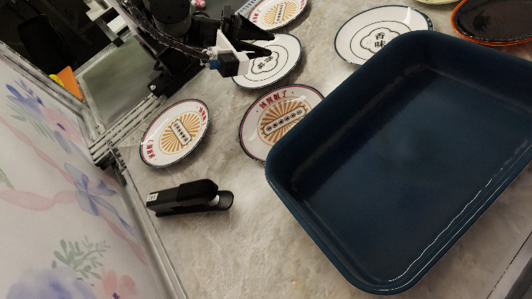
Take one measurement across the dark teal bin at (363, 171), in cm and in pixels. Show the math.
True size ≈ 35.5 cm
Edges: (315, 243), (506, 53)
Size in the image = √((506 - 315)² + (243 - 53)²) = 269 px
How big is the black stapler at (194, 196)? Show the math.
True size ≈ 15.1 cm
Edges: (146, 201), (232, 193)
Size in the image = √((232 - 146)² + (201 - 193)²) = 86 px
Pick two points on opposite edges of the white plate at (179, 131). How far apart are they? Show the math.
True size ≈ 17.8 cm
Edges: (144, 163), (204, 103)
Size in the image = √((204 - 144)² + (163 - 103)²) = 85 px
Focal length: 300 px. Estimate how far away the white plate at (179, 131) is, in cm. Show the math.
Distance = focal length · true size / size in the image = 300 · 17.8 / 85 = 62.8 cm
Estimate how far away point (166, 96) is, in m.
0.793
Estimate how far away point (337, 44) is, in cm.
62.3
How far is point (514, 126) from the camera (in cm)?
41.0
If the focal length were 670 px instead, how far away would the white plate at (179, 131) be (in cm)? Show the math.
Distance = focal length · true size / size in the image = 670 · 17.8 / 85 = 140.3 cm
